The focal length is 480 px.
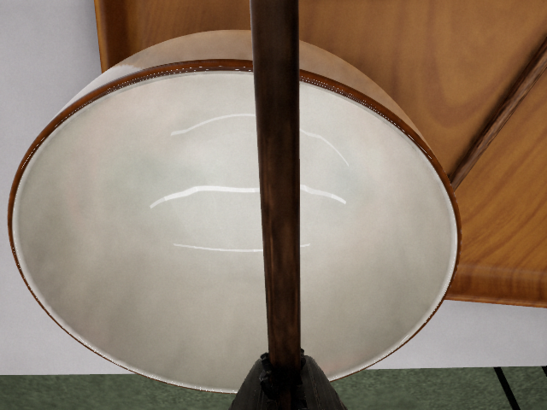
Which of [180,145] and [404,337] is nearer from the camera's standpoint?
[404,337]

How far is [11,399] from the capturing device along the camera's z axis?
137.8 cm

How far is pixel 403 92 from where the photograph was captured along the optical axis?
0.551ft

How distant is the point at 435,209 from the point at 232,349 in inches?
3.45

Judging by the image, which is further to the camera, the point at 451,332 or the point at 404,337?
the point at 451,332

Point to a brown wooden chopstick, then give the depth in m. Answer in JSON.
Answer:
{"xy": [279, 191], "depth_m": 0.059}

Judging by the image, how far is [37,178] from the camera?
11.9cm

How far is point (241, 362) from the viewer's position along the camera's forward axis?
0.554ft

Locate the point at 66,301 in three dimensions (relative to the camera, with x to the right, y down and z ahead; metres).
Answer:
(-0.061, 0.028, 0.143)

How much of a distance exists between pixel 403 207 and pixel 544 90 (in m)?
0.068

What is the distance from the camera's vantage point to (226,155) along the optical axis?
174mm

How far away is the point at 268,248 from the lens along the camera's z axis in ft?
0.216

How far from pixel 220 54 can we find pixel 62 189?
7.1cm

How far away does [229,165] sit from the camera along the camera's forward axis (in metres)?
0.176

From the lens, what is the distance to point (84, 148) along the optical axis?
0.465 ft

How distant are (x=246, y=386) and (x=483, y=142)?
0.133m

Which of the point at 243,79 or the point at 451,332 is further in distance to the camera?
the point at 451,332

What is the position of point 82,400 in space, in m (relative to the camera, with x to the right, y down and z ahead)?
(-0.541, 0.553, 1.372)
